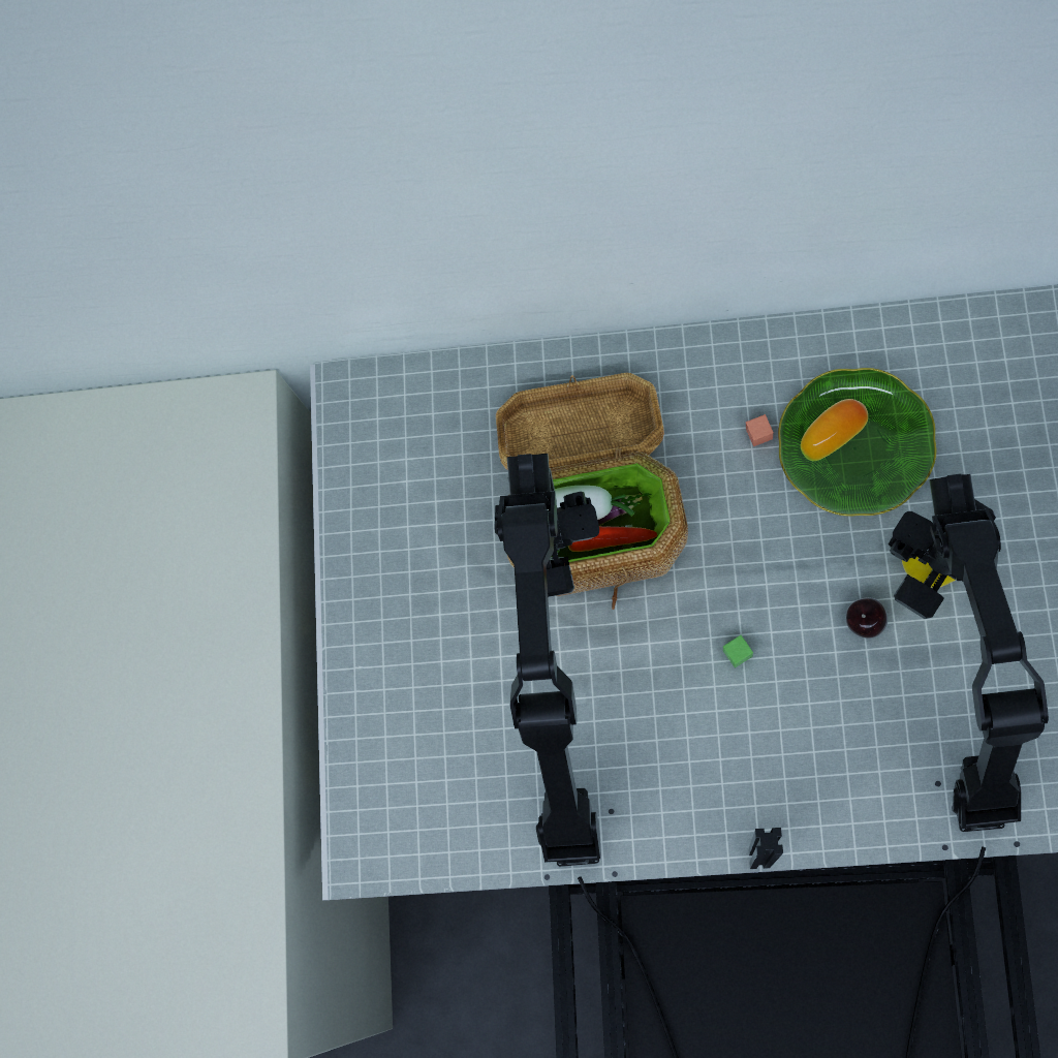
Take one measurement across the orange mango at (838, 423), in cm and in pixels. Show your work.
Actual size ≈ 12.1 cm
Edge pixels: (802, 453), (863, 404)
Size in the image = √((863 - 802)² + (453 - 404)²) = 78 px
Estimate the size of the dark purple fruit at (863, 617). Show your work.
Actual size ≈ 6.3 cm
Edge pixels: (845, 617), (887, 617)
Size in the image = 887 - 845 = 42 px
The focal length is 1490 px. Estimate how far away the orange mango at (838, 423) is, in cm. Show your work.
Depth = focal length · actual size / size in the image = 1490 · 12.1 / 78 = 231.1 cm
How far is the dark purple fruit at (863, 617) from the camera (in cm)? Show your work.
Depth = focal length · actual size / size in the image = 1490 · 6.3 / 42 = 223.5 cm
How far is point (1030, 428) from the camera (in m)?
2.358
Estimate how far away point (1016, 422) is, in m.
2.362
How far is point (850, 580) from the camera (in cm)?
233.3
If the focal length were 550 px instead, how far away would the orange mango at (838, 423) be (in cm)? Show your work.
Depth = focal length · actual size / size in the image = 550 · 12.1 / 78 = 85.3 cm
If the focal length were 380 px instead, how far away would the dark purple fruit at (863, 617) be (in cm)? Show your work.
Depth = focal length · actual size / size in the image = 380 · 6.3 / 42 = 57.0 cm
